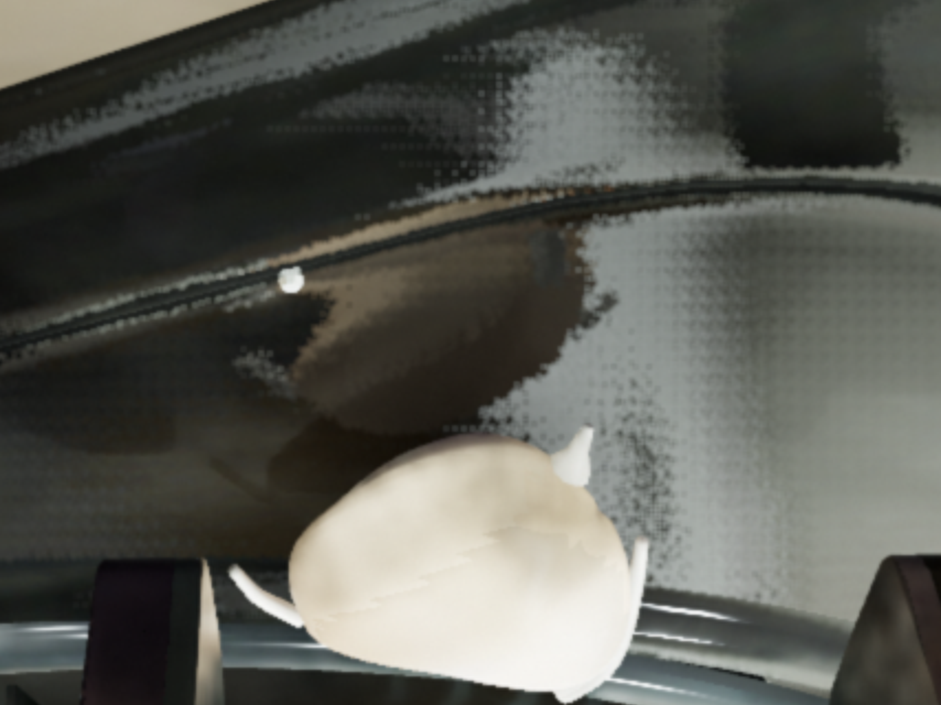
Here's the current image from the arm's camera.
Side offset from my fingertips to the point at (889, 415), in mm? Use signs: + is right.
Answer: +31
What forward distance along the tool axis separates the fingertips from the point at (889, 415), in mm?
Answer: 18
